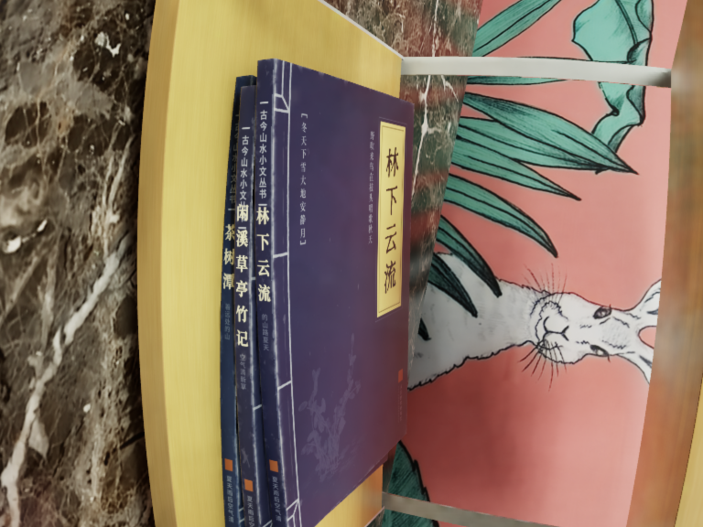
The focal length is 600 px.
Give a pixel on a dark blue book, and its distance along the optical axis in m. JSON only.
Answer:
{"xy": [313, 238], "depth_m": 0.225}

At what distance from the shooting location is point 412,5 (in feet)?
1.497

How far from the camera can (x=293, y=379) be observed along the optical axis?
218 millimetres

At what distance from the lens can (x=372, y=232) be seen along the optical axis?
0.893 feet

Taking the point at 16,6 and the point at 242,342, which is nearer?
the point at 16,6

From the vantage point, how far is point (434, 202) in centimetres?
53.9

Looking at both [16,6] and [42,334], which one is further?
[42,334]

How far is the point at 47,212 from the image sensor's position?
0.607ft

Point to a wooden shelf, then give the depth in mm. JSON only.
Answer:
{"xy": [197, 42], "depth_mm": 192}

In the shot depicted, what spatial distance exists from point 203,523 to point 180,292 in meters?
0.089

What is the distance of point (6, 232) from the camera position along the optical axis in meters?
0.171

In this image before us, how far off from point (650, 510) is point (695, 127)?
13.7cm

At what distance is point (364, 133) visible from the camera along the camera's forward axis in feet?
0.845

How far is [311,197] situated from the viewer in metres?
0.222

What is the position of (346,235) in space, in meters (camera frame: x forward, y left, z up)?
(0.250, 0.002, 0.012)

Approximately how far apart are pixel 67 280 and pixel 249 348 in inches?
2.75

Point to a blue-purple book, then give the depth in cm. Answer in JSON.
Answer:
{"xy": [254, 421], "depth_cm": 21.0}

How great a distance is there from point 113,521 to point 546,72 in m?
0.316

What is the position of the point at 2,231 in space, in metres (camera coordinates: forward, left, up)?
(0.169, 0.111, 0.013)
